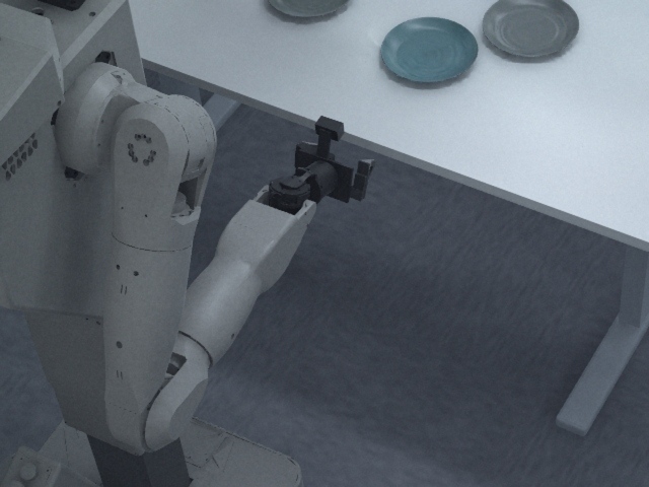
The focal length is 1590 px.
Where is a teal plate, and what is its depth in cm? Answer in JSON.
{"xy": [429, 55], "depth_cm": 304.1}
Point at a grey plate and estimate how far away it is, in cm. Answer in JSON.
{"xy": [520, 24], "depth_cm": 307.8}
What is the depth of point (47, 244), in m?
2.24
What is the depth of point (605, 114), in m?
2.91
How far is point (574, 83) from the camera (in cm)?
296.7
